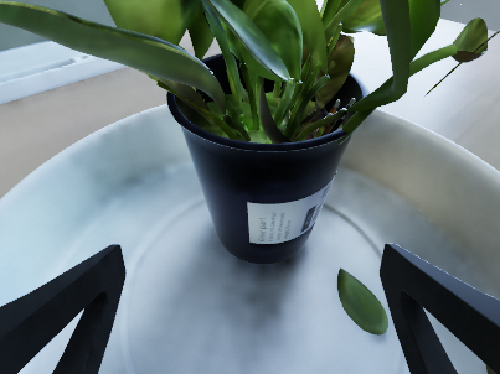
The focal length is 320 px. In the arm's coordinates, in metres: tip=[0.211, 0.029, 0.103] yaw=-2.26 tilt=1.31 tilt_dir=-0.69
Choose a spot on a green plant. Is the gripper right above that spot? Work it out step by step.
Green plant: pixel (245, 118)
Spot straight below the gripper: (252, 346)
Error right in the picture ≈ -0.002 m
Error up in the picture ≈ 0.071 m
Picture right, in the arm's axes = (cos(yaw), sin(yaw)) = (cos(-2.26), sin(-2.26)) = (-0.636, -0.772)
Picture up, in the arm's axes = (-sin(yaw), cos(yaw)) = (0.772, -0.636)
Move = error right * picture right + error up * picture up = -0.002 * (-0.636, -0.772) + 0.071 * (0.772, -0.636) = (0.056, -0.044) m
Target = tip + move = (0.211, 0.029) + (0.056, -0.044) = (0.267, -0.015) m
Length of the move = sqrt(0.056^2 + (-0.044)^2) = 0.071 m
Lined up (within 0.02 m)? 0.071 >= 0.02, so no
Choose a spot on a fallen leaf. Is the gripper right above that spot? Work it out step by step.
Fallen leaf: pixel (360, 301)
Spot straight below the gripper: (252, 346)
Error right in the picture ≈ 0.058 m
Error up in the picture ≈ 0.021 m
Picture right, in the arm's axes = (cos(yaw), sin(yaw)) = (cos(-2.26), sin(-2.26)) = (-0.636, -0.772)
Picture up, in the arm's axes = (-sin(yaw), cos(yaw)) = (0.772, -0.636)
Move = error right * picture right + error up * picture up = 0.058 * (-0.636, -0.772) + 0.021 * (0.772, -0.636) = (-0.021, -0.058) m
Target = tip + move = (0.211, 0.029) + (-0.021, -0.058) = (0.190, -0.029) m
Length of the move = sqrt((-0.021)^2 + (-0.058)^2) = 0.062 m
Lined up (within 0.02 m)? 0.062 >= 0.02, so no
